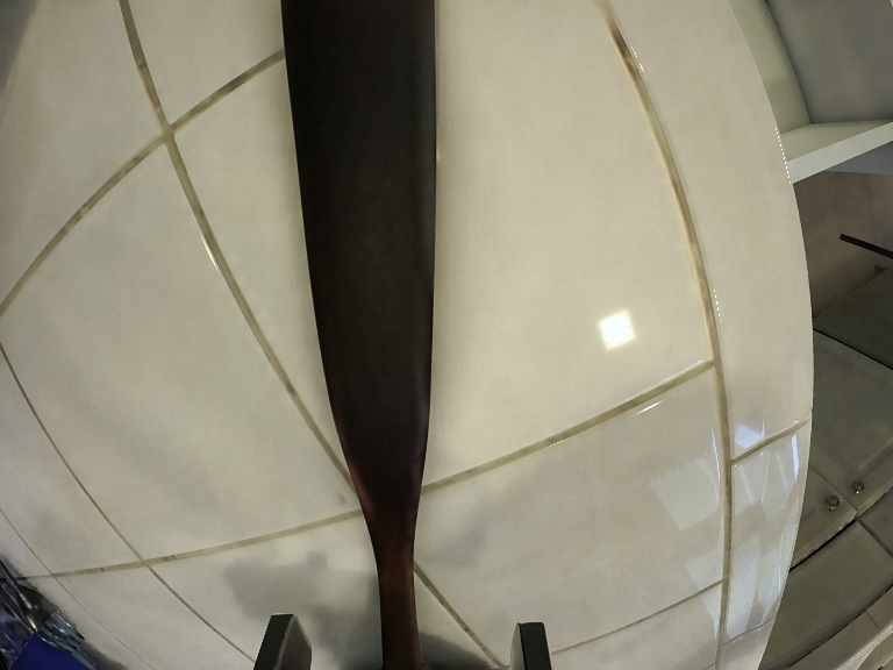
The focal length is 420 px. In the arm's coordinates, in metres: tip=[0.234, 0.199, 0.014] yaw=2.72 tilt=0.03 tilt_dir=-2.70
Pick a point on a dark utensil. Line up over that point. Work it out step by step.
Dark utensil: pixel (388, 189)
Going straight down, the gripper lands at: (411, 577)
Gap right in the image ≈ -0.001 m
Gap up in the image ≈ 0.107 m
Image right, in the arm's axes = (cos(yaw), sin(yaw)) = (cos(2.72), sin(2.72)) = (-0.912, 0.409)
Image up, in the arm's axes = (-sin(yaw), cos(yaw)) = (-0.409, -0.912)
Move = gap right · image right + gap up · image up = -0.001 · (-0.912, 0.409) + 0.107 · (-0.409, -0.912) = (-0.043, -0.098) m
New position = tip + move = (0.234, 0.199) + (-0.043, -0.098) = (0.191, 0.101) m
Distance to move = √((-0.043)² + (-0.098)²) = 0.107 m
Already lined up (within 0.02 m)? 0.107 ≥ 0.02, so no
